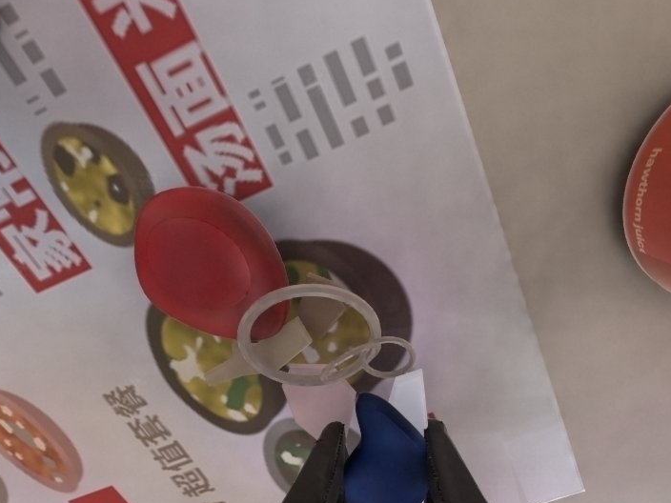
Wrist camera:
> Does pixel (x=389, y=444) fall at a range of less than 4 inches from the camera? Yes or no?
Yes
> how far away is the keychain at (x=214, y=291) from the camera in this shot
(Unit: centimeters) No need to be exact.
The camera is 8 centimeters from the keychain at (x=214, y=291).
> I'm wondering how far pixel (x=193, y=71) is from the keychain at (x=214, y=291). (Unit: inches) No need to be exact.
roughly 2 inches
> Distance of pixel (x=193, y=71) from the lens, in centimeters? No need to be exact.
Somewhere near 9 centimeters.
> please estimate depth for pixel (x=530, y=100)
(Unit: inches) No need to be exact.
Depth: 3 inches.
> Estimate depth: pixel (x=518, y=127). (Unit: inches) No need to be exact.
Roughly 3 inches.
